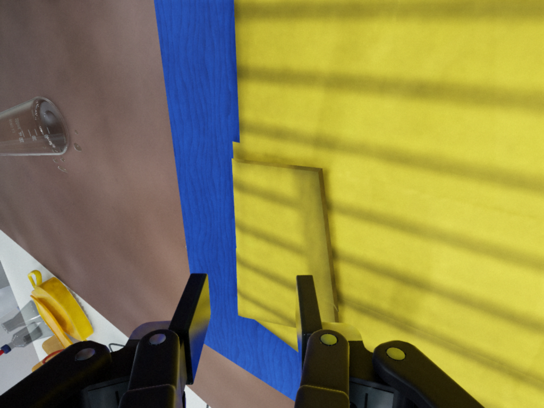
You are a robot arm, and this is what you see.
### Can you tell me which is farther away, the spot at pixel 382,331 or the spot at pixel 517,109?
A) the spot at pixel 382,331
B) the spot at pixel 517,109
A

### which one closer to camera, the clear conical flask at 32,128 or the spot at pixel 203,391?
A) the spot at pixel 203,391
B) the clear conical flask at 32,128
B

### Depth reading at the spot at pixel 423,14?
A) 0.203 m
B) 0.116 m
B

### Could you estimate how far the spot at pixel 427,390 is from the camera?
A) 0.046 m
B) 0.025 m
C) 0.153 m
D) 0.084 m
D

